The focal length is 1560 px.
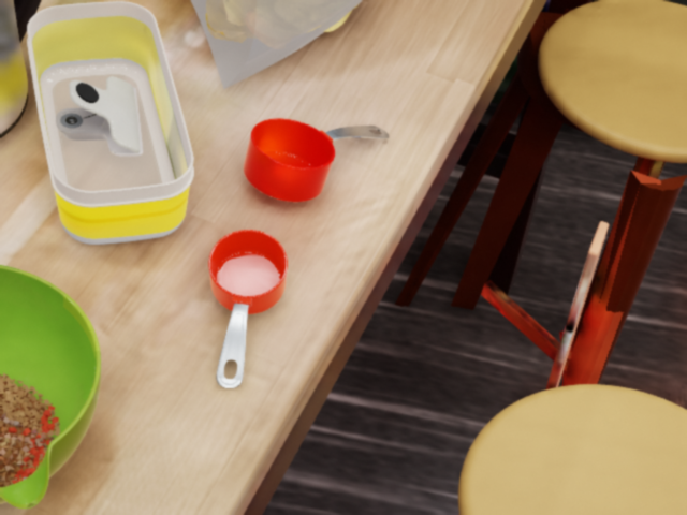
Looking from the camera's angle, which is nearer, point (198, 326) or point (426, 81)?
point (198, 326)

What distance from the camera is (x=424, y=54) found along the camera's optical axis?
147.1cm

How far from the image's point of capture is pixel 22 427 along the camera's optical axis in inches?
43.76

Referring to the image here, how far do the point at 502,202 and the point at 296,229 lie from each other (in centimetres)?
111.3

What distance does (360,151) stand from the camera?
4.486 ft

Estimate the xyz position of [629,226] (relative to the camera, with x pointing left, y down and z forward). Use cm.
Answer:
(-35.3, -3.8, 191.8)

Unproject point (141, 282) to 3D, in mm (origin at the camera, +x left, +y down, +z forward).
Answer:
(161, 20, 1235)

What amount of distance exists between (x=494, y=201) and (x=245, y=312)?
122.4 centimetres

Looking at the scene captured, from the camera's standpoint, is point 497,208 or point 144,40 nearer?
point 144,40

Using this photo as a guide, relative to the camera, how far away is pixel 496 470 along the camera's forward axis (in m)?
1.528

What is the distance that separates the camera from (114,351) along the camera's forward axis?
118.4 centimetres

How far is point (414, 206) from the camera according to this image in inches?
53.49

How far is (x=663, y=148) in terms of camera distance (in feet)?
6.196

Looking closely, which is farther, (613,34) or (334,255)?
(613,34)

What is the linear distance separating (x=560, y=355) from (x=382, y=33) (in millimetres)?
638

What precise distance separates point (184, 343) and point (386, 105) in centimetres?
34.0

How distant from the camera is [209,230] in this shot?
128.2cm
